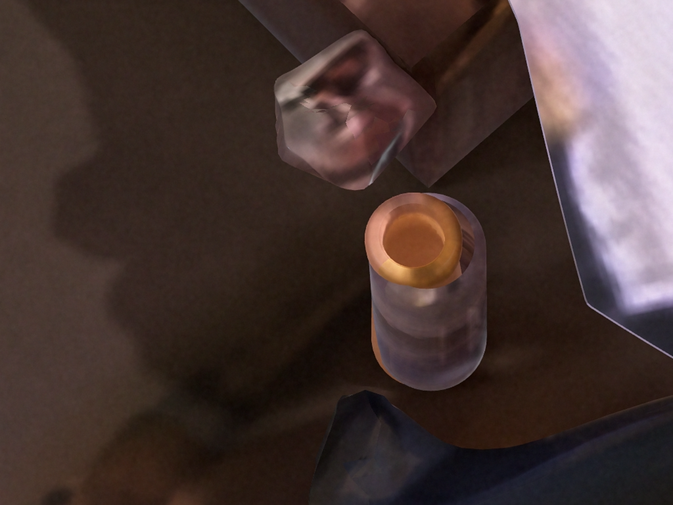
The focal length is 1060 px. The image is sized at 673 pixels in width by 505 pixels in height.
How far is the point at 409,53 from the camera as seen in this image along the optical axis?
289 millimetres

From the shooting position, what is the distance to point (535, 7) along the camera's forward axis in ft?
0.770

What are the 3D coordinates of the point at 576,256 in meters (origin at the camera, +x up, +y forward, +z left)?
(-0.001, 0.220, -0.050)

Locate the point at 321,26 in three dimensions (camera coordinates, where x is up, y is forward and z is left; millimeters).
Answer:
(69, 326, 5)

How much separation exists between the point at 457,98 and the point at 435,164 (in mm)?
43

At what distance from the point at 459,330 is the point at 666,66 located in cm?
9.7

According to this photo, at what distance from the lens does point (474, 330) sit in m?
0.309

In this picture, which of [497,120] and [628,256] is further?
[497,120]

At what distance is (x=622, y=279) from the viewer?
8.61 inches

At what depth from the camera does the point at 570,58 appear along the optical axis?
23.2 cm

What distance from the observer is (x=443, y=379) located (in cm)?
34.2

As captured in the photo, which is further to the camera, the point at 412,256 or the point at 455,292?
the point at 412,256

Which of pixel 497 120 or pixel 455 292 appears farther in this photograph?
pixel 497 120

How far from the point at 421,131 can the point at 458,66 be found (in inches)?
1.26

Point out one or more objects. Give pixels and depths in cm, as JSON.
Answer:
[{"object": "cone", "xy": [401, 239], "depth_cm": 29.1}]

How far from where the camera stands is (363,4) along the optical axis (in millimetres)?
293

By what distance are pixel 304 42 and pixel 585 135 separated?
0.158 meters

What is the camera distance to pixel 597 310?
217 mm
